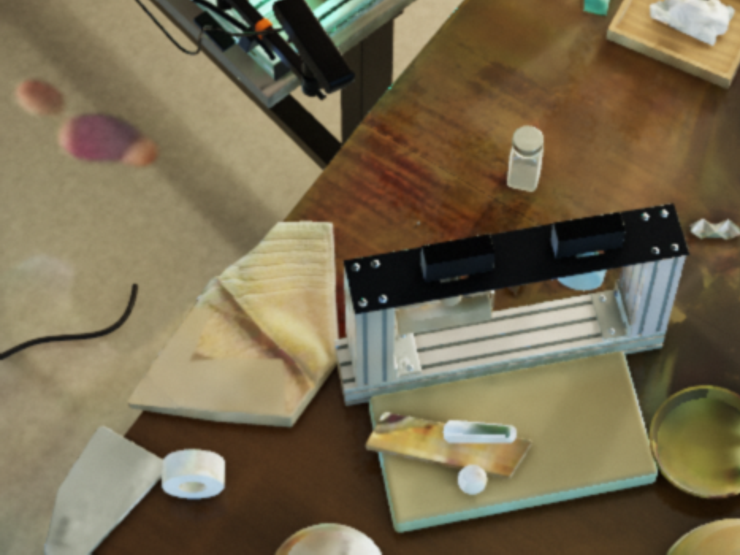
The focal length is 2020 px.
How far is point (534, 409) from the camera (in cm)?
270.9
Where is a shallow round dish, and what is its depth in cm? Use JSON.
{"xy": [710, 462], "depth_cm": 271.7}
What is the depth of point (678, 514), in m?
2.68
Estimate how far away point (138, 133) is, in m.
3.83
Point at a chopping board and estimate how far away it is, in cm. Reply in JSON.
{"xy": [585, 408], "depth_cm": 271.4}
